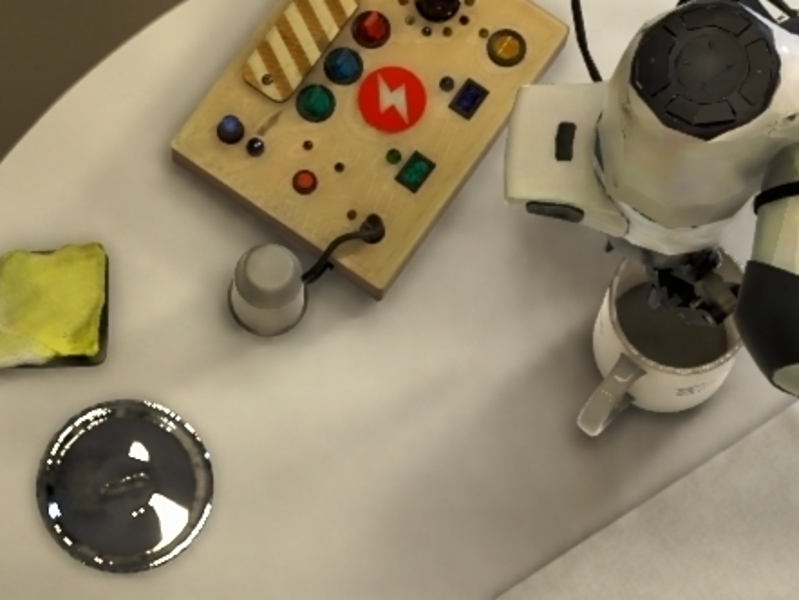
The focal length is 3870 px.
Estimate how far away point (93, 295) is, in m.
2.204
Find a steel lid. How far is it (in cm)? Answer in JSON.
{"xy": [112, 485], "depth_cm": 217.2}
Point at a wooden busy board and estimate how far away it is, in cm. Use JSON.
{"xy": [443, 51], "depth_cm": 224.9}
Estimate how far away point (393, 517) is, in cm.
219.5
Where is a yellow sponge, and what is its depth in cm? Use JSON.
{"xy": [64, 328], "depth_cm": 220.1}
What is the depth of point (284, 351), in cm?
222.0
